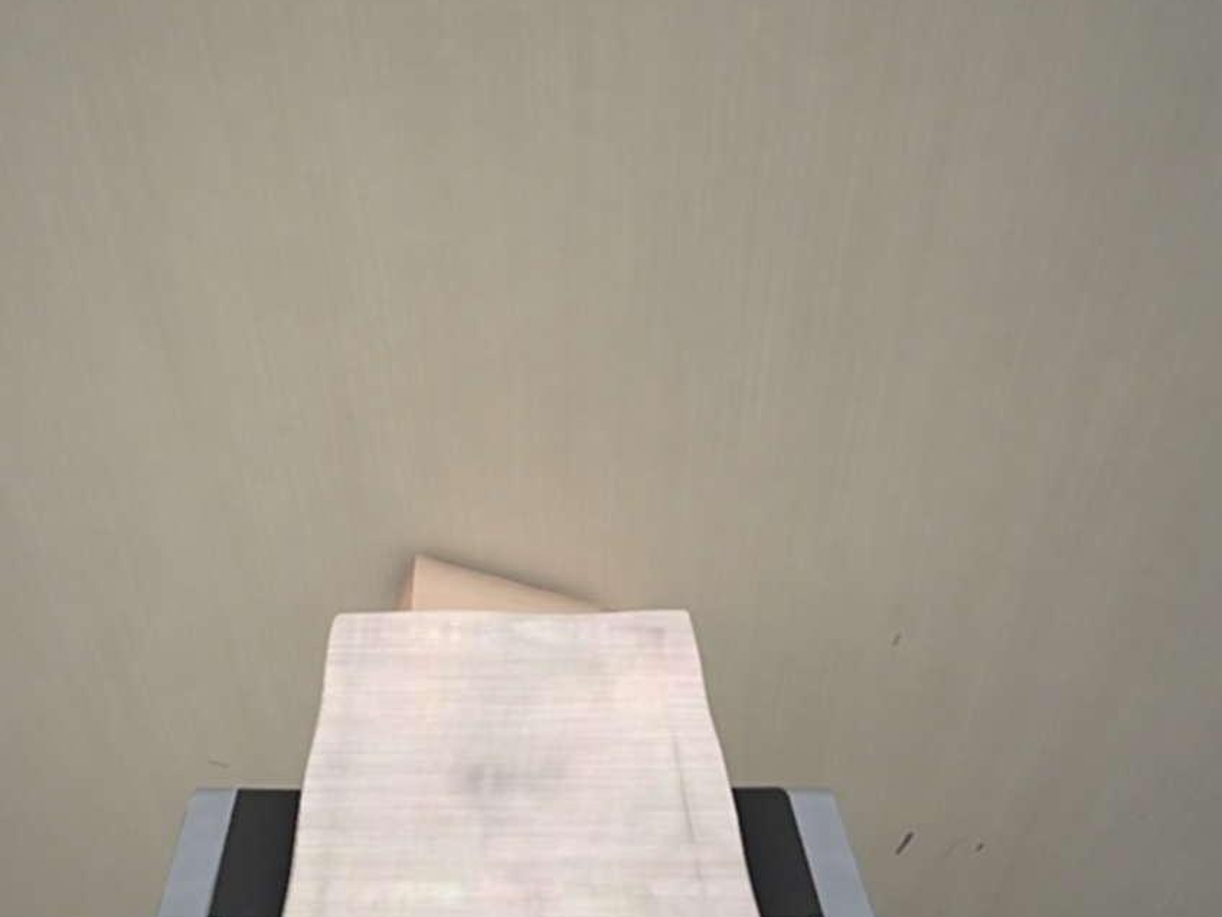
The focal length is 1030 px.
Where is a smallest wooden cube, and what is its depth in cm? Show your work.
Position in the image: (512, 808)
Edges: (295, 843), (742, 843)
Size in pixels = 742 - 295 = 447 px
True size: about 3.9 cm
Distance from the camera = focal length * true size / size in pixels = 1030 * 3.9 / 447 = 9.0 cm
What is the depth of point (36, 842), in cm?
42.3
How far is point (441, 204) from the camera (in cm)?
26.5
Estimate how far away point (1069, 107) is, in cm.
25.1
